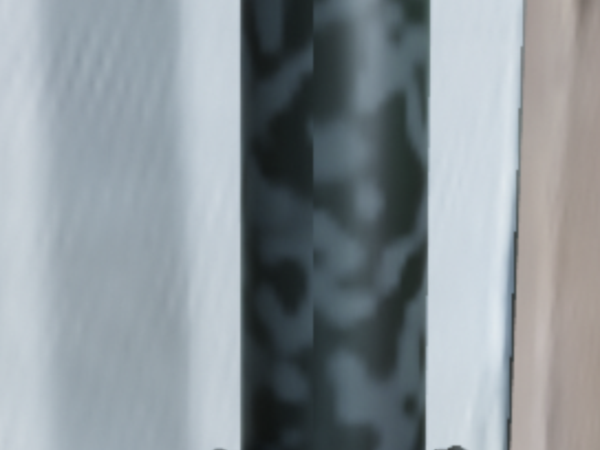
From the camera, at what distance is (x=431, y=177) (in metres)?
0.178

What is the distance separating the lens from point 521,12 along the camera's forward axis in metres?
0.183

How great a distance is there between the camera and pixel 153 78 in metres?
0.160

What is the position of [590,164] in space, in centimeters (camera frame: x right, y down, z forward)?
(5.2, -1.1, 21.7)

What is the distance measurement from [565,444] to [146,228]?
98 millimetres

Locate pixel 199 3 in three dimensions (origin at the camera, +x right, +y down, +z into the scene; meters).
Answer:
(-0.014, -0.030, 0.162)

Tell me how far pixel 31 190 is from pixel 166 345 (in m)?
0.028

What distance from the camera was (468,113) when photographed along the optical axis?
18.0 cm

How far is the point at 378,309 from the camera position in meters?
0.111

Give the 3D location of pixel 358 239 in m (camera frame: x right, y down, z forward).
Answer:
(0.005, 0.001, 0.109)

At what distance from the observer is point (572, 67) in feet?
0.700

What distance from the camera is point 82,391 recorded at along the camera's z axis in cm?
16.0

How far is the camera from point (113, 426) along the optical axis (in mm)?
162

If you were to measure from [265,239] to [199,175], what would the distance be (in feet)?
0.175

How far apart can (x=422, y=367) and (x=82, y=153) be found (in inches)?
2.44

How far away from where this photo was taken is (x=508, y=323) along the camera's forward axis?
0.613 feet
